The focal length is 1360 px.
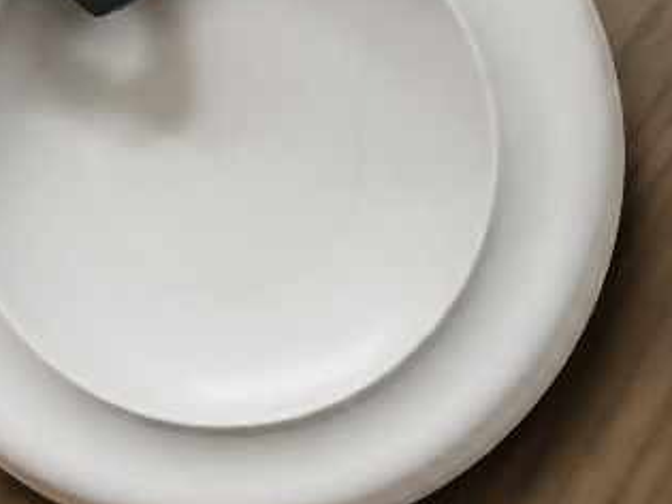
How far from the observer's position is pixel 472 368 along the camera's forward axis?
0.993ft

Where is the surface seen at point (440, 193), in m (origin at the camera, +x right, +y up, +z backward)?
(0.023, 0.013, -0.302)

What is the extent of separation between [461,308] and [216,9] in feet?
0.28

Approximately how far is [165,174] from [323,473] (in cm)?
7.5

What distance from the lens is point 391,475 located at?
0.998 feet

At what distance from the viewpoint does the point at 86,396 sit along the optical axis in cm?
30.4

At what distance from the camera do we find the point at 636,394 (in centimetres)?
32.5

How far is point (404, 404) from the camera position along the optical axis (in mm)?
303

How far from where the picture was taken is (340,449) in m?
0.30

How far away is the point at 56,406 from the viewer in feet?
1.00

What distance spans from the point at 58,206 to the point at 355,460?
0.09m

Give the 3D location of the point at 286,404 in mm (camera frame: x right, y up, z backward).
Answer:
(-11, -34, -304)

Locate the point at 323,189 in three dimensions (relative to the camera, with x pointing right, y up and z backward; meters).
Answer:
(-0.003, 0.014, -0.302)

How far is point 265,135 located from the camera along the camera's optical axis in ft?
0.99

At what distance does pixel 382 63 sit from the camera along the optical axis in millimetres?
301
